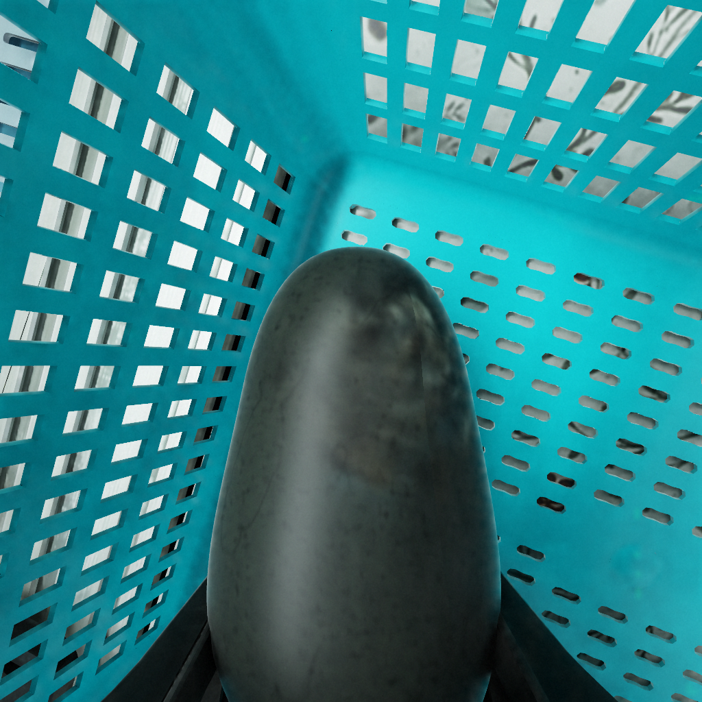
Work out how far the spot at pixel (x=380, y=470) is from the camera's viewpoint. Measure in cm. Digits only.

6.1

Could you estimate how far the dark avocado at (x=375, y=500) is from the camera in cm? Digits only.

6.0

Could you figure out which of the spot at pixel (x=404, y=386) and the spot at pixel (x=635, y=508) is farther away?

spot at pixel (x=635, y=508)

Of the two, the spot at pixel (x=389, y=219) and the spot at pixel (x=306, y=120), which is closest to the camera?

spot at pixel (x=306, y=120)

